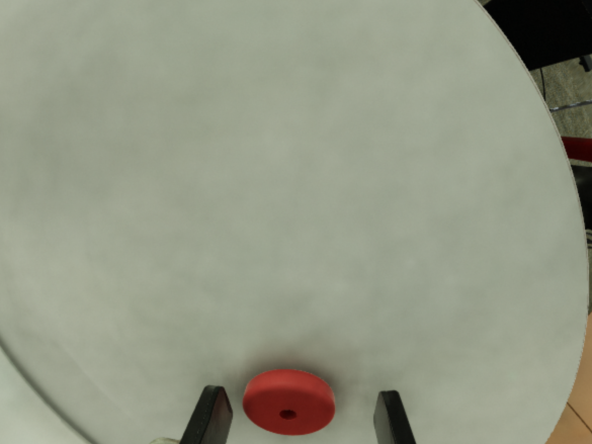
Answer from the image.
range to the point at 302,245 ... 86 mm.
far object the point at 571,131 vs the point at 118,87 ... The point at 571,131.
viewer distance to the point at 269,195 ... 83 mm.
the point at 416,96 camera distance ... 72 mm.
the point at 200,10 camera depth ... 69 mm.
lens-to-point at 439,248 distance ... 83 mm.
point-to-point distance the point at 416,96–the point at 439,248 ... 49 mm.
